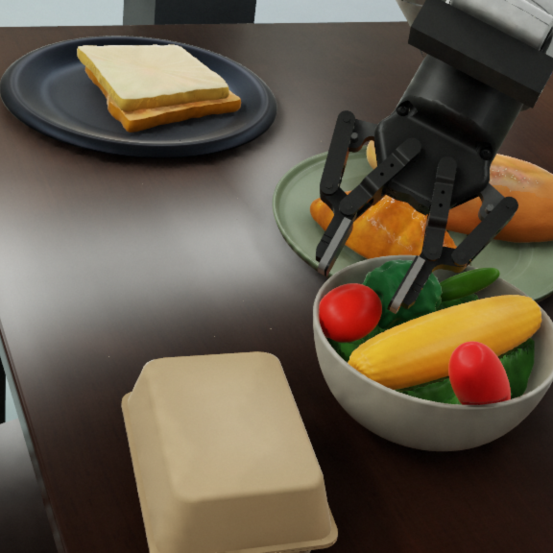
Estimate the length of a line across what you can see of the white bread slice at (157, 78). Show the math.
True size ≈ 11.9 cm
Edges: (97, 78), (222, 78)
Apparent size = 222 - 97 = 125 px
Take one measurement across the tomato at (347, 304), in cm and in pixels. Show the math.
True size ≈ 3.8 cm
Edges: (341, 285), (359, 338)
Apparent size = √((359 - 341)² + (338 - 285)²) = 56 px
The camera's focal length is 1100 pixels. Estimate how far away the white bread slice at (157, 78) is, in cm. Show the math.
Distance = focal length · true size / apparent size = 1100 · 11.9 / 125 = 104.7 cm
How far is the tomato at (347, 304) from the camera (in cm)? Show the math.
Distance = focal length · true size / apparent size = 1100 · 3.8 / 56 = 74.6 cm
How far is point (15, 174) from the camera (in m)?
0.927
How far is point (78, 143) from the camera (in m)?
0.965
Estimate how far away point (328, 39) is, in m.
1.294
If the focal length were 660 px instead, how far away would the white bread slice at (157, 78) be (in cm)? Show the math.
Distance = focal length · true size / apparent size = 660 · 11.9 / 125 = 62.8 cm
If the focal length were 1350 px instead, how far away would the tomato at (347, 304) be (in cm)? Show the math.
Distance = focal length · true size / apparent size = 1350 · 3.8 / 56 = 91.6 cm
